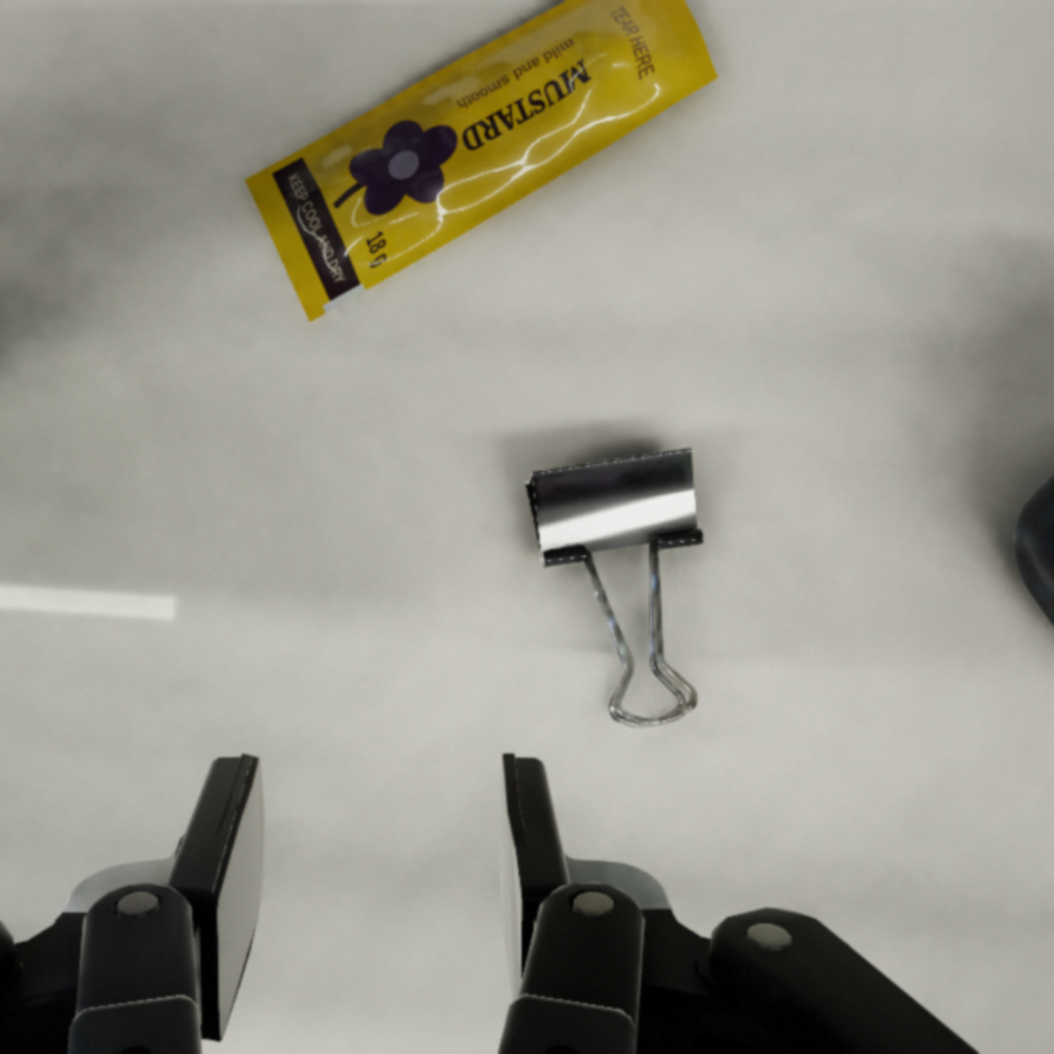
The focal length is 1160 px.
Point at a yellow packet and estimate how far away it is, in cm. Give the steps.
Position in the image: (571, 70)
Endpoints: (277, 250), (692, 17)
Size in pixels = √((692 - 277)² + (250 - 17)²) = 476 px
Actual size ≈ 10.4 cm
Depth = focal length × actual size / size in pixels = 1160 × 10.4 / 476 = 25.3 cm
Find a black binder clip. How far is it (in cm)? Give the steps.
Position in the image: (601, 508)
Endpoints: (607, 459), (647, 727)
Size in pixels = √((647 - 607)² + (727 - 459)²) = 271 px
Actual size ≈ 5.3 cm
Depth = focal length × actual size / size in pixels = 1160 × 5.3 / 271 = 22.7 cm
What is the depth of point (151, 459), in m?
0.254
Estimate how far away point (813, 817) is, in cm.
23.7
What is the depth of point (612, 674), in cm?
24.3
